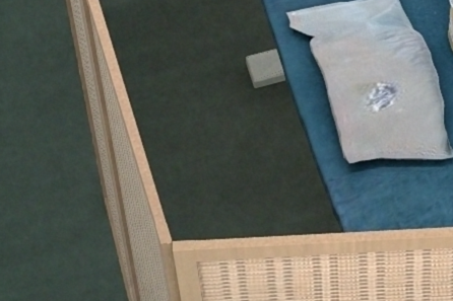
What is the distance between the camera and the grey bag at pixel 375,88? 14.7 feet
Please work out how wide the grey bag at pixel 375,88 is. 0.7 feet
